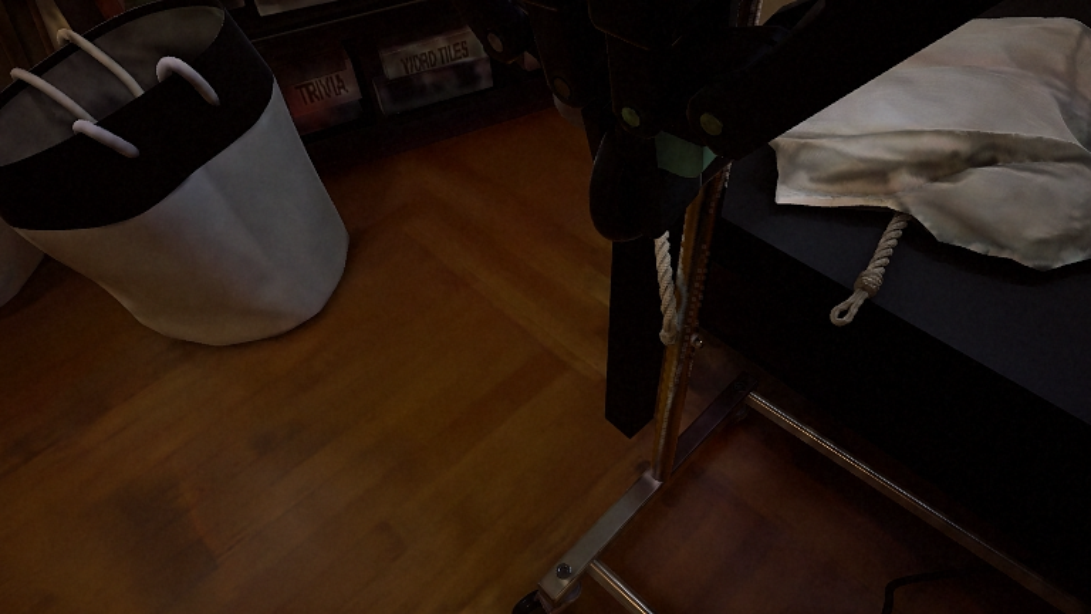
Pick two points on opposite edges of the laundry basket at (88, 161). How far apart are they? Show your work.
Actual size ≈ 50.8 cm
Edges: (84, 32), (230, 344)
Size in the image = sqrt((230 - 84)^2 + (344 - 32)^2) = 344 px
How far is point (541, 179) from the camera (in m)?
1.279
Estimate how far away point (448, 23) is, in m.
1.333
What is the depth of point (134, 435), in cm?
94.5
